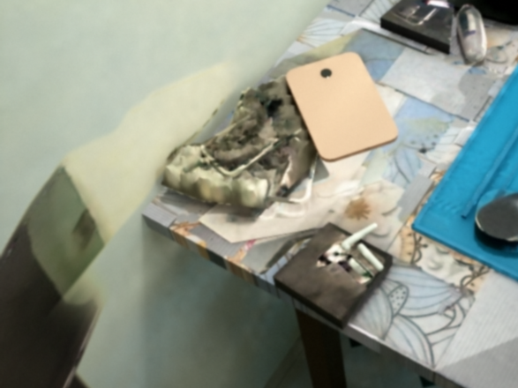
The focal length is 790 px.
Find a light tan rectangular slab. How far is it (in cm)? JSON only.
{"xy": [327, 91], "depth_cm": 93.5}
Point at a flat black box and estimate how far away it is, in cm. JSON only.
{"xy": [427, 26], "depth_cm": 105.4}
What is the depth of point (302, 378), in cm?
154.7
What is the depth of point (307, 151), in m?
0.92
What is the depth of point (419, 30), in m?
1.05
